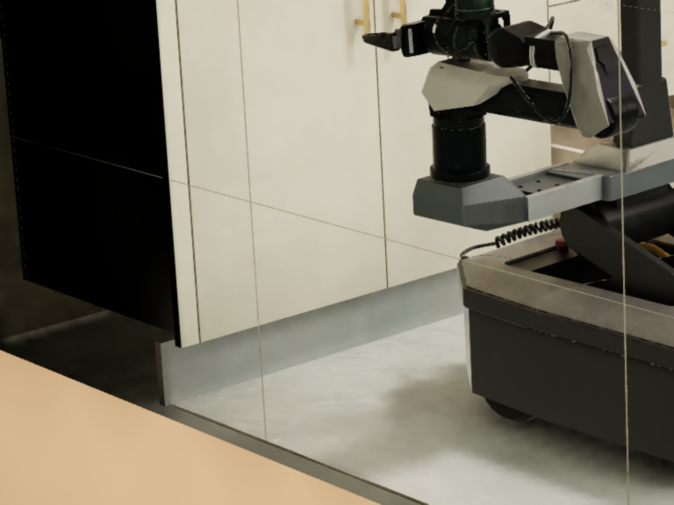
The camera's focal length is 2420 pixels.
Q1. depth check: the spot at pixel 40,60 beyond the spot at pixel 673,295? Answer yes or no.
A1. Yes.

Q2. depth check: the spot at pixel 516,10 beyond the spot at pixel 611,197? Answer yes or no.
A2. Yes.

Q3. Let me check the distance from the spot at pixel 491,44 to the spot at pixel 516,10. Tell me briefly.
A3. 3.0 feet or so.

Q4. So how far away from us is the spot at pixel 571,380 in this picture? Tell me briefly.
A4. About 12.1 feet.

